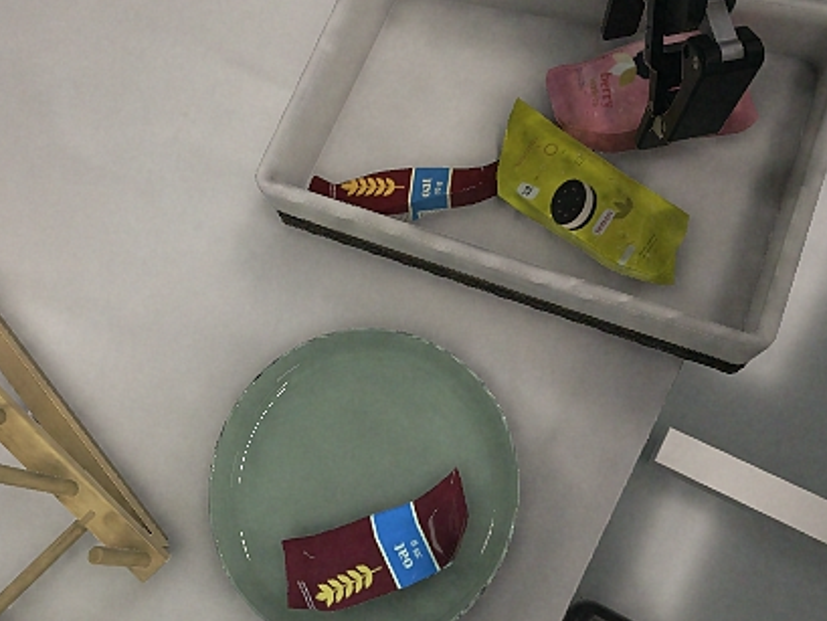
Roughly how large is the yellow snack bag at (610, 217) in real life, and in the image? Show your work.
True size ≈ 12.4 cm
Endpoints: (503, 144), (675, 262)
Size in pixels = sqrt((675 - 503)^2 + (262 - 144)^2) = 209 px
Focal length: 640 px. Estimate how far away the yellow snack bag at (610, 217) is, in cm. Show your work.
Distance = focal length * true size / size in pixels = 640 * 12.4 / 209 = 38.0 cm
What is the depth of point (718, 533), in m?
1.00
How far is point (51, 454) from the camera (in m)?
0.36
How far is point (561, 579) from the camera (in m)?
0.35
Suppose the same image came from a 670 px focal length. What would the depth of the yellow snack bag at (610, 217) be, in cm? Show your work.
Distance = focal length * true size / size in pixels = 670 * 12.4 / 209 = 39.8 cm
